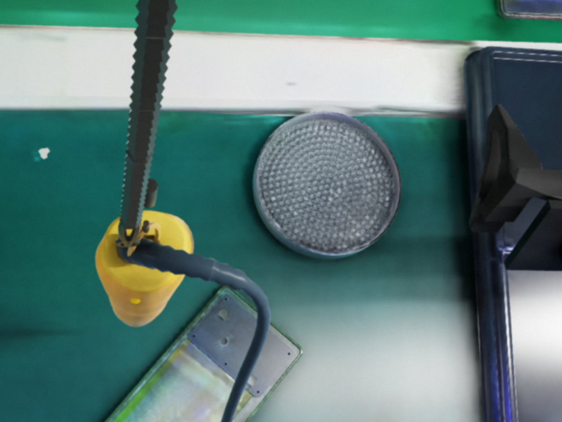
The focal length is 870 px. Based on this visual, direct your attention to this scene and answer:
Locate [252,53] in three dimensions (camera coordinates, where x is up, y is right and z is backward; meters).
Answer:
(0.129, -0.024, -0.707)

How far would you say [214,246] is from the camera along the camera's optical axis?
678 mm

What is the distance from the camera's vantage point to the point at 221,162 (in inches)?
27.41

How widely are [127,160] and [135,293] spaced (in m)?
0.14

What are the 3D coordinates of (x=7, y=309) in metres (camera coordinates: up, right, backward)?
(-0.072, -0.201, -0.638)

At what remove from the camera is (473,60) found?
2.379 ft

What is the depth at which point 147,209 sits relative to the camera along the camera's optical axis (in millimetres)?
676

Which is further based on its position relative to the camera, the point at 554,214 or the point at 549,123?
the point at 549,123

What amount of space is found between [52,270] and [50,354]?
6.2 centimetres

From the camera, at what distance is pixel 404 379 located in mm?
678

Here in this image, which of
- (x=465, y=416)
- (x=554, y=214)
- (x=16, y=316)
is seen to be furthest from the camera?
(x=465, y=416)

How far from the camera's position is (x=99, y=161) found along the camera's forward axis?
0.68m

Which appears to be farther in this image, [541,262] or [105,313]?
[105,313]

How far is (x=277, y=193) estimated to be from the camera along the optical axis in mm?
687

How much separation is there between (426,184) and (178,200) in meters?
0.21

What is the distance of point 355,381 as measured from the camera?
67.1cm

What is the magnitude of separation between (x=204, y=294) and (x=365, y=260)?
13.2 centimetres
